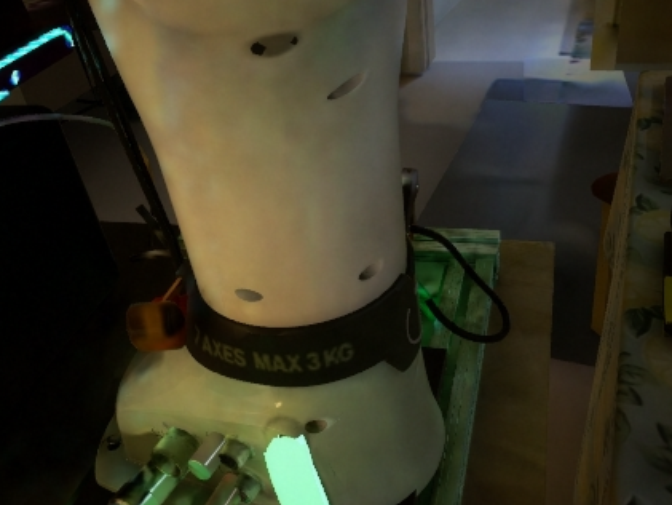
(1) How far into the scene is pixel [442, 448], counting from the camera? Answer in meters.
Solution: 0.409
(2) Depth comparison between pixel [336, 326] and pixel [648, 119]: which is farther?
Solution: pixel [648, 119]
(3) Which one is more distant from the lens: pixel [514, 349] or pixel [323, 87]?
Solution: pixel [514, 349]
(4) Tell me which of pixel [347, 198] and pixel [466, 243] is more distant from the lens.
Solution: pixel [466, 243]
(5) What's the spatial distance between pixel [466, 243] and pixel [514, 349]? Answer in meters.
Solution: 0.105
